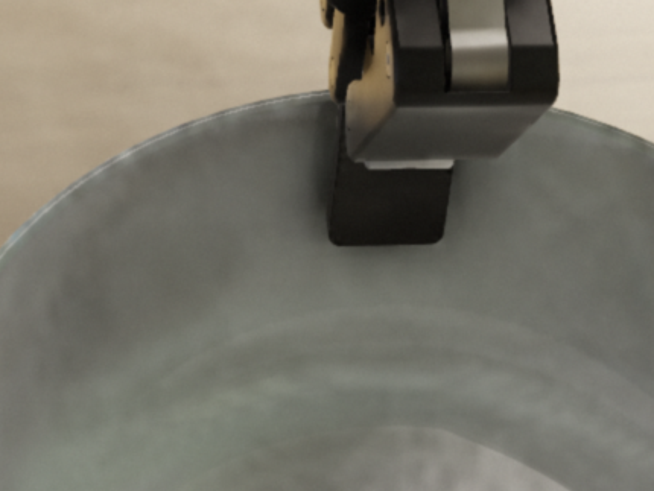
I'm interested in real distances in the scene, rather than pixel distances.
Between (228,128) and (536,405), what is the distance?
0.288 feet

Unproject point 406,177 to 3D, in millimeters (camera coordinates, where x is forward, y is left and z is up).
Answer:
(705, -14, 12)

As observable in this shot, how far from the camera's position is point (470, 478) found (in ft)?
2.408

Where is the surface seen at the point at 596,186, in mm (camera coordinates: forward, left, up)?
(710, -49, 11)

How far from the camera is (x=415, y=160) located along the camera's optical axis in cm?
66.7

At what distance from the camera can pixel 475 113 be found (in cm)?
62.4

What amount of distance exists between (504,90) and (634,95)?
0.611ft

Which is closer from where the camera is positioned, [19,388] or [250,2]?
[19,388]

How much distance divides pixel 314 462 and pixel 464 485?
0.094ft

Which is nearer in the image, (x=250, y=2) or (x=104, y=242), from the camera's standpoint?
(x=104, y=242)

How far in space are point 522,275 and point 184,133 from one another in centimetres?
7.6

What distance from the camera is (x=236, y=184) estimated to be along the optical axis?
2.325 ft

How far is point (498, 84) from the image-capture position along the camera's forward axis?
0.618 metres

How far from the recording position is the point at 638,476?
0.734 meters

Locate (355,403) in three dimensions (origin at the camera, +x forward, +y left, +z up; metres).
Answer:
(0.740, -0.005, -0.030)

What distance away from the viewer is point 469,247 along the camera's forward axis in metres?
0.729

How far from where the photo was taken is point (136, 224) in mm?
701

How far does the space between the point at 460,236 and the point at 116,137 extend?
9.0 cm

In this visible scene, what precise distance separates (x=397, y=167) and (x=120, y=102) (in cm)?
11.5

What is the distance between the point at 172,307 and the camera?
2.365ft
